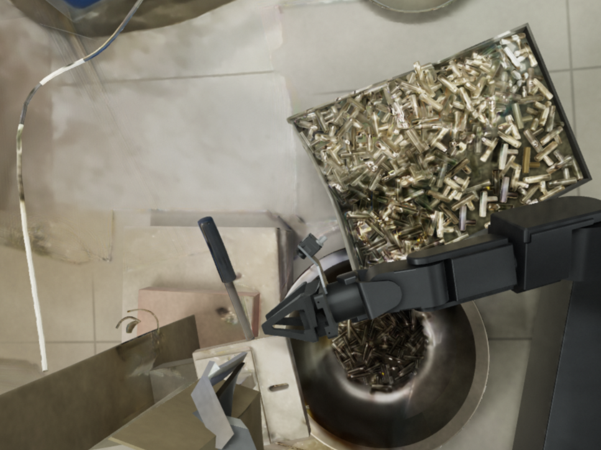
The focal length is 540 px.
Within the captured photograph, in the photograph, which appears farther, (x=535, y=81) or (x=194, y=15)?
(x=194, y=15)

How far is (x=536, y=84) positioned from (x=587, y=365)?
0.51 m

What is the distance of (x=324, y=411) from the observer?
122.6 cm

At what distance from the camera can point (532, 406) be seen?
1075mm

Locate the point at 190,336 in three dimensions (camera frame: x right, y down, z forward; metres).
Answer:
(-0.236, 0.238, 1.148)

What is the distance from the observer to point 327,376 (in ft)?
4.20

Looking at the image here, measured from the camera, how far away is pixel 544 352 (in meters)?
1.05

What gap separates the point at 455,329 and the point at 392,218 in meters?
0.34

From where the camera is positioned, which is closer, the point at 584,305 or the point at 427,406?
the point at 584,305

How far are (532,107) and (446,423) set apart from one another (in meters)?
0.67

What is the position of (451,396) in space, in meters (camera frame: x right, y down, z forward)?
(0.330, 0.376, 1.169)

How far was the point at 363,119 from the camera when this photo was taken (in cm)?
101.2

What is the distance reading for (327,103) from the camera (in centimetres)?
103.8

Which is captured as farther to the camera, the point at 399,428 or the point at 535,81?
the point at 399,428

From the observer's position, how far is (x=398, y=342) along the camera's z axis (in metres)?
1.24

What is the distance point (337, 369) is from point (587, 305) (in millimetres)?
574

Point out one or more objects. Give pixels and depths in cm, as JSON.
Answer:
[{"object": "thin wire", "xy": [21, 193], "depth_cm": 85.4}, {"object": "dark-handled lever", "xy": [217, 242], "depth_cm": 77.2}]

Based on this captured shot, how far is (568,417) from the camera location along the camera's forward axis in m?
0.96
